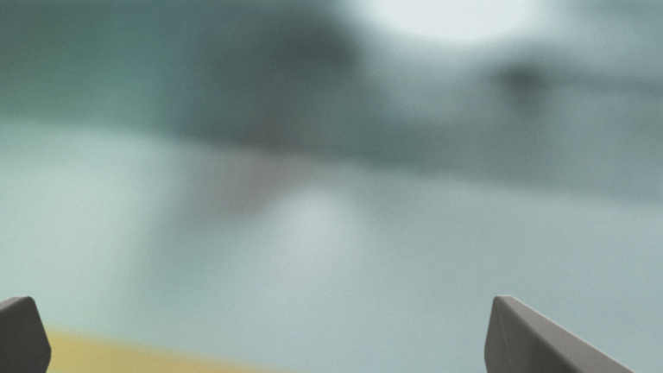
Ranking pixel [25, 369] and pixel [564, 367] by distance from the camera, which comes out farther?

pixel [25, 369]

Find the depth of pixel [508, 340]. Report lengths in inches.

around 3.1 in

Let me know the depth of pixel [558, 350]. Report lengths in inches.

around 2.5 in

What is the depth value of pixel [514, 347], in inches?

around 3.0 in

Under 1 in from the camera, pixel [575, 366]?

no

